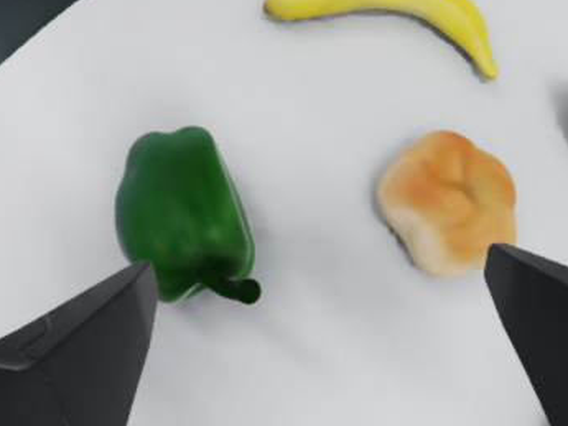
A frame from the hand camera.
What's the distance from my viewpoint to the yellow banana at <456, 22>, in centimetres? The yellow banana at <456, 22> sits about 30.4 cm away.
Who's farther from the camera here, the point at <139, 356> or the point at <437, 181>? The point at <437, 181> is the farther one.
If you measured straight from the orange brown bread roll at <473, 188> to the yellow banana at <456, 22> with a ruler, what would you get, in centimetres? Straight line: 13.8 cm.
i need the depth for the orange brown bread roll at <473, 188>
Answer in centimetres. 25.8 cm.
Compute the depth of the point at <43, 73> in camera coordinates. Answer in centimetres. The depth is 29.3 cm.
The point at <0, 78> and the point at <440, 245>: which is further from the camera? The point at <0, 78>, by depth.
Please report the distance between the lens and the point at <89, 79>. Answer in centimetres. Approximately 29.4 cm.
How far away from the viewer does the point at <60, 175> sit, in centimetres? Roughly 27.7 cm.
